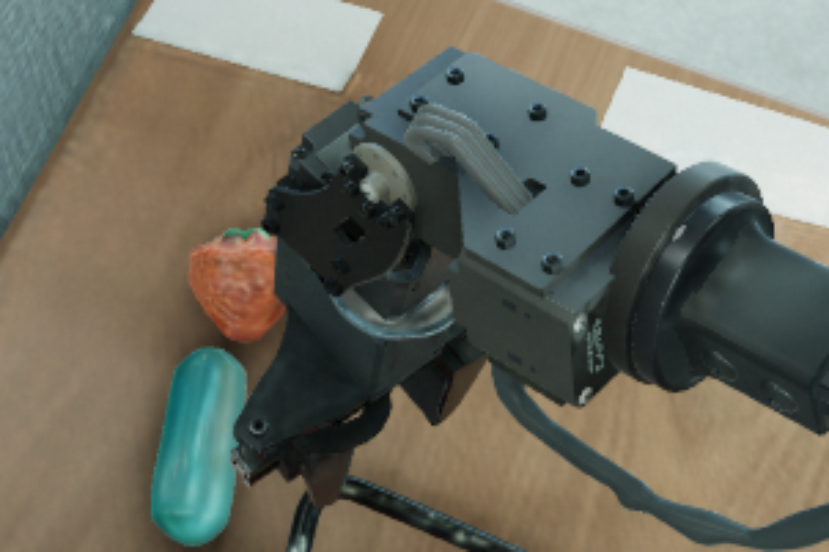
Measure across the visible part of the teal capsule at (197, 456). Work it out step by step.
Actual size ~ 7.0 cm
Endpoints: (183, 543), (216, 349)
Size in the image = sqrt((216 - 183)**2 + (543 - 349)**2) = 197 px
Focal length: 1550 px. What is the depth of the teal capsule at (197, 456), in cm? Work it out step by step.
Distance from the camera = focal length * actual size / size in the image = 1550 * 7.0 / 197 = 55.1 cm
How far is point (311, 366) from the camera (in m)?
0.447
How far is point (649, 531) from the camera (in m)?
0.572
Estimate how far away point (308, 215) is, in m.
0.388
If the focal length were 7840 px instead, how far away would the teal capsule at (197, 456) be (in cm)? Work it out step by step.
Distance from the camera = focal length * actual size / size in the image = 7840 * 7.0 / 197 = 278.6 cm
